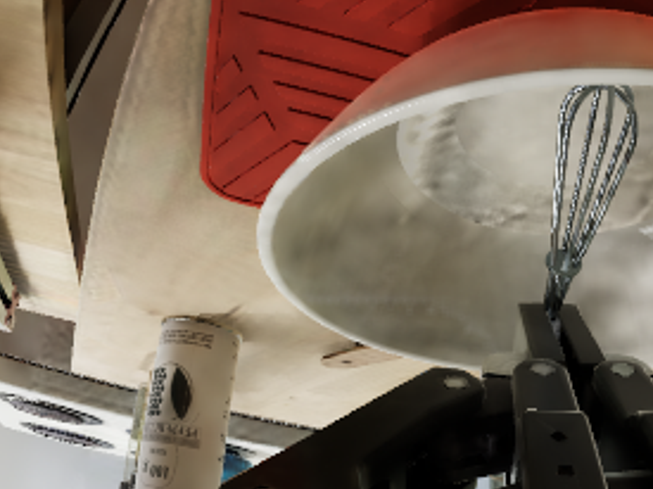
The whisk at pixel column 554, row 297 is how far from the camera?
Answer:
Approx. 0.14 m.
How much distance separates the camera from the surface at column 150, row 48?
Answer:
Approx. 0.16 m.
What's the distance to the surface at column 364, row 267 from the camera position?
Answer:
Approx. 0.17 m.
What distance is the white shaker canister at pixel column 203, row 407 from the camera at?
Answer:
Approx. 0.33 m.
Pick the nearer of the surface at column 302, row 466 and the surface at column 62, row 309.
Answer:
The surface at column 302, row 466.
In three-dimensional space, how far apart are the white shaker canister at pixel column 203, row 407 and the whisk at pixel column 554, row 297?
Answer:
Approx. 0.24 m.
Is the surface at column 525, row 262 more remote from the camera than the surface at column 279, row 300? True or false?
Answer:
False.
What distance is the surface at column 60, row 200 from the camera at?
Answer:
Approx. 0.36 m.
